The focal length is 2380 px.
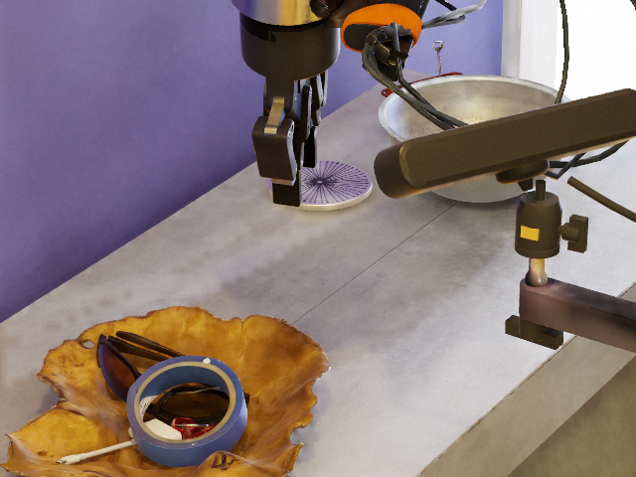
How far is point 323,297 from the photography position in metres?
2.156

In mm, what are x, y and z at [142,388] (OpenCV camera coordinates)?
(-140, 120, 1902)

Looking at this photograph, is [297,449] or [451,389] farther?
[451,389]

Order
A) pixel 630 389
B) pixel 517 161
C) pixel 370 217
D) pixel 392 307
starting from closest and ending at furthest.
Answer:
pixel 517 161 < pixel 392 307 < pixel 370 217 < pixel 630 389

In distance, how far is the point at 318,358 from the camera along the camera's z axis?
1965 millimetres

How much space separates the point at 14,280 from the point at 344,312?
30.2 centimetres

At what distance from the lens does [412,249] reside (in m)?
2.238

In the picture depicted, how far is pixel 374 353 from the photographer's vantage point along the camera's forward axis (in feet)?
6.769

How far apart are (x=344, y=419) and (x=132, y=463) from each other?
7.42 inches

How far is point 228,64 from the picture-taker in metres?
2.391

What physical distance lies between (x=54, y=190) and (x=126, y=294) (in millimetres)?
117

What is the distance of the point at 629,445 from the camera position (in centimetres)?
260.1

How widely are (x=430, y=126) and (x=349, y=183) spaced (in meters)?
0.117

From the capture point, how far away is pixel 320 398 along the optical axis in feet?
6.545

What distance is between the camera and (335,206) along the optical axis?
91.05 inches

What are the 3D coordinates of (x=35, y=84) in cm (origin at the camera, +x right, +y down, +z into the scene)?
(-25.2, -13.7, 211.7)

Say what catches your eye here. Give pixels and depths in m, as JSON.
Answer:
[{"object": "blue masking tape", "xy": [207, 371], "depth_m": 1.912}, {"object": "black sunglasses", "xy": [111, 368], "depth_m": 1.943}, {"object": "white adapter cable", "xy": [125, 444], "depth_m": 1.893}]

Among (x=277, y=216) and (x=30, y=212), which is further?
(x=277, y=216)
